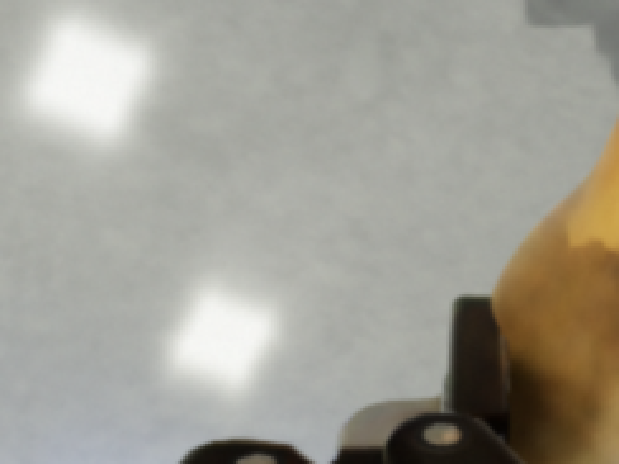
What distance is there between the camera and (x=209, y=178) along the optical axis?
301 millimetres

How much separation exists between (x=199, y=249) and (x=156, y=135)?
38mm

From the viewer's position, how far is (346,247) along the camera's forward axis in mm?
312

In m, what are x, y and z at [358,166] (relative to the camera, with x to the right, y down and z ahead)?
(0.013, -0.017, 0.295)

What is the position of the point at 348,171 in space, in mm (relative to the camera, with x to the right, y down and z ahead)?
(10, -16, 296)

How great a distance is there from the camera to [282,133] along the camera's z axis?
290 millimetres

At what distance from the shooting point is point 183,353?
0.342 m

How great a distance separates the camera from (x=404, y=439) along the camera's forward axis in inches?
4.56

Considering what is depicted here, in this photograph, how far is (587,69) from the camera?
271 millimetres

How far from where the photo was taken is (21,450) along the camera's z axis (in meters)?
0.373

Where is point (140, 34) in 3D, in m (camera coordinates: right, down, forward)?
(-0.039, -0.046, 0.276)

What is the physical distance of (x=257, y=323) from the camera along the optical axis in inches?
13.09

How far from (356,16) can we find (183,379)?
0.132m

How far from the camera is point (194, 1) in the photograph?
0.883ft

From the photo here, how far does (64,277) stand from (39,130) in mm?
48
